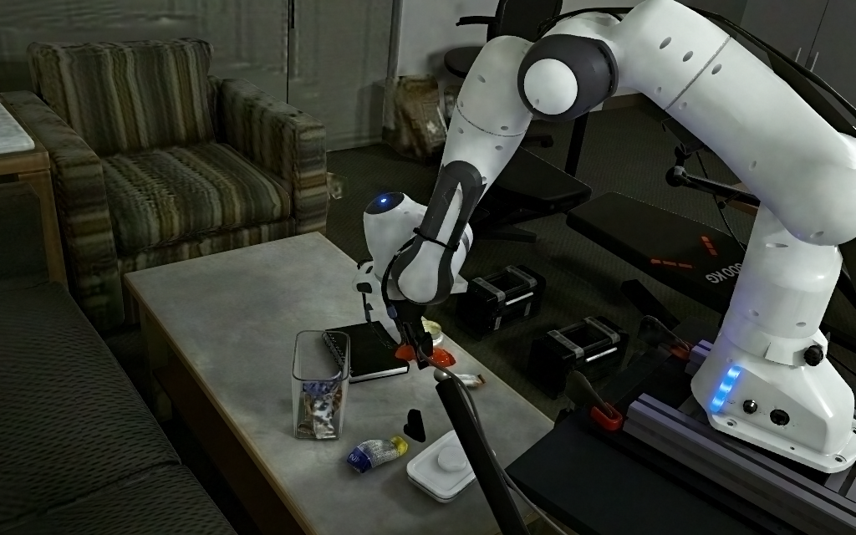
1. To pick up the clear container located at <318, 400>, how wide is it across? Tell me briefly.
It measures about 0.10m.
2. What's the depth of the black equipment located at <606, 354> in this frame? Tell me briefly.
Looks like 2.33m.
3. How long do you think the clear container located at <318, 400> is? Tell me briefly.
0.21m.
